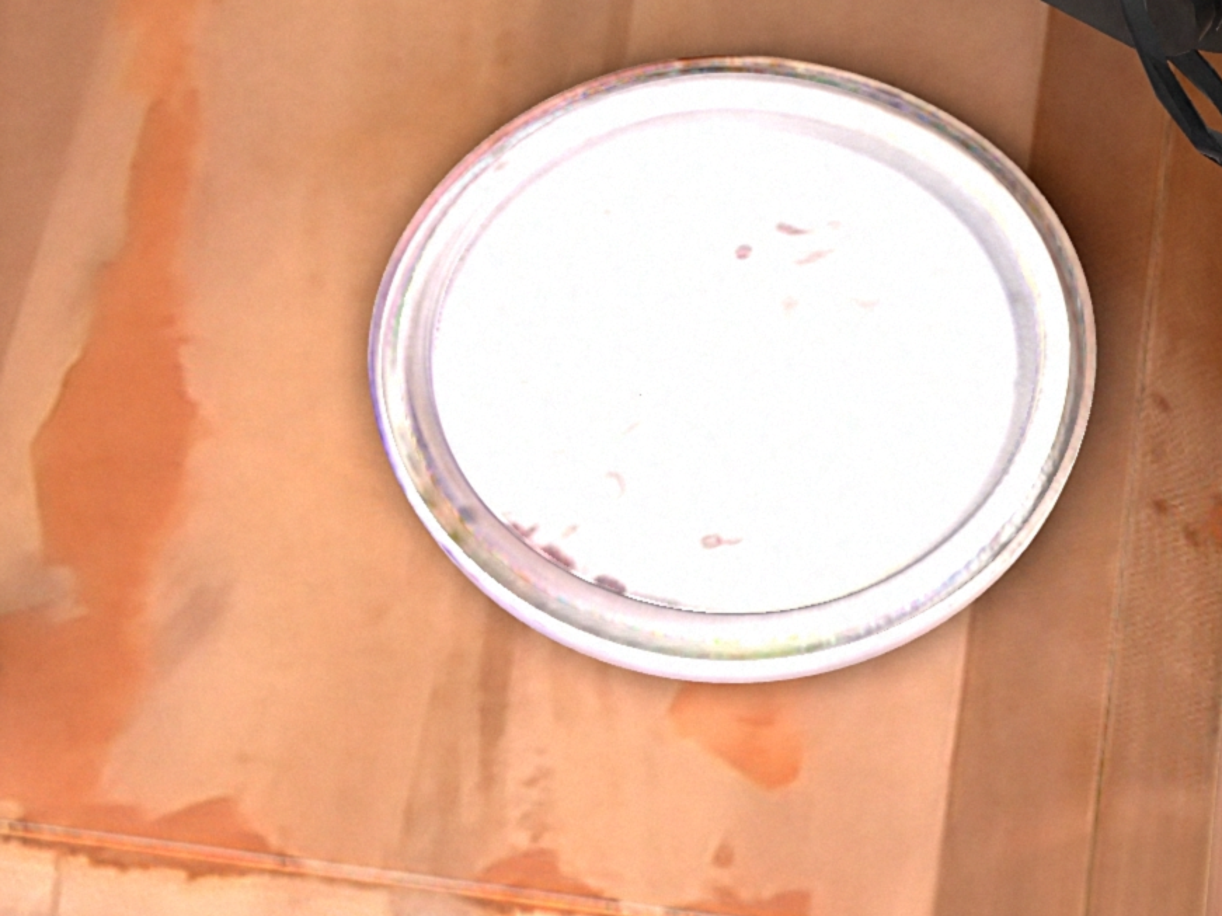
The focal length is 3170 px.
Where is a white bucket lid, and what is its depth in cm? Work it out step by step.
Pixel: (803, 487)
Endpoints: (391, 254), (1066, 479)
Size in pixels = √((1066 − 391)² + (479 − 254)²) = 712 px
Actual size ≈ 18.7 cm
Distance = focal length × actual size / size in pixels = 3170 × 18.7 / 712 = 83.3 cm
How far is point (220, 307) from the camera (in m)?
0.837
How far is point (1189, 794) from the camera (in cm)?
76.6
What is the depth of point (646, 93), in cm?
85.2
